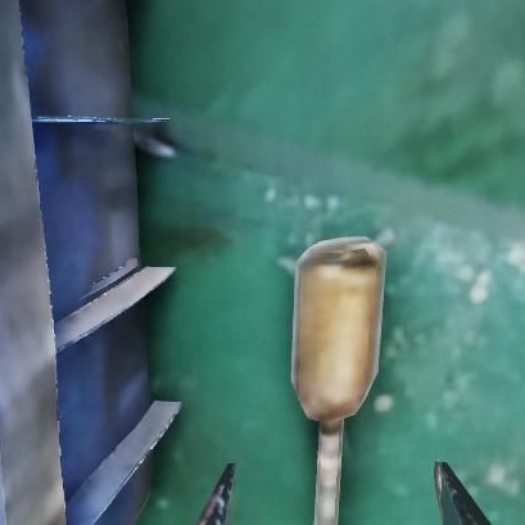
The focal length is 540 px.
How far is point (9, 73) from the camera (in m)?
0.10
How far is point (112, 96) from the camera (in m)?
0.17
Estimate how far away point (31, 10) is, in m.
0.13
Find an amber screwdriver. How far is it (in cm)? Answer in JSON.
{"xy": [333, 285], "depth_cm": 15.8}
